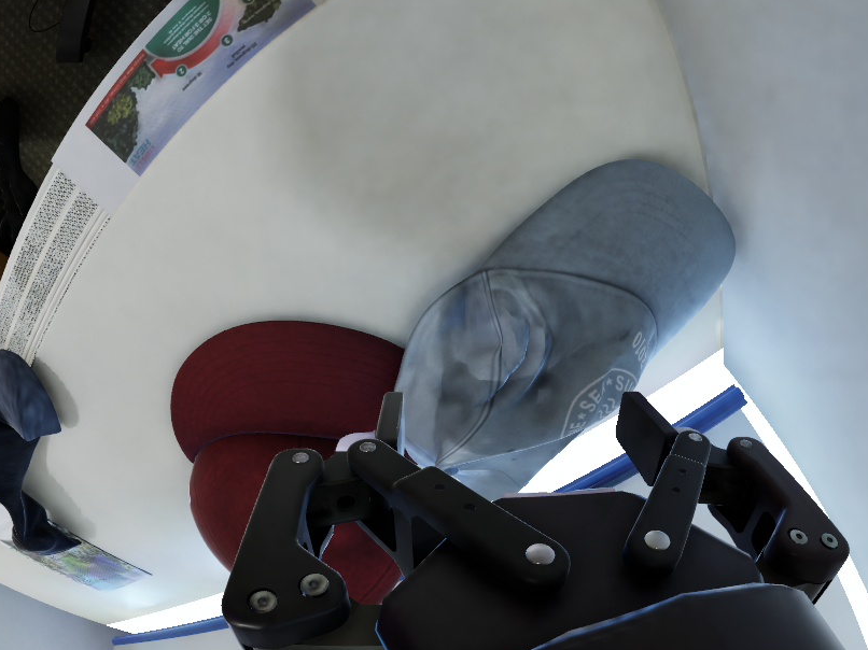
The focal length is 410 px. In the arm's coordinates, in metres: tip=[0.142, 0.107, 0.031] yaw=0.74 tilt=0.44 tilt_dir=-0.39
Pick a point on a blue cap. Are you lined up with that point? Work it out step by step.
Blue cap: pixel (497, 363)
Going straight down, the gripper lands at: (474, 314)
Error right in the image ≈ 0.002 m
Error up in the image ≈ -0.003 m
Image right, in the arm's axes = (cos(yaw), sin(yaw)) = (cos(0.74), sin(0.74)) = (0.738, 0.674)
Image up, in the arm's axes = (-sin(yaw), cos(yaw)) = (-0.674, 0.738)
Move = error right × image right + error up × image up = 0.002 × (0.738, 0.674) + (-0.003) × (-0.674, 0.738) = (0.003, -0.001) m
New position = tip + move = (0.142, 0.107) + (0.003, -0.001) = (0.145, 0.106) m
Length of the move = √(0.003² + (-0.001)²) = 0.003 m
Lined up (within 0.02 m)? 0.003 < 0.02, so yes
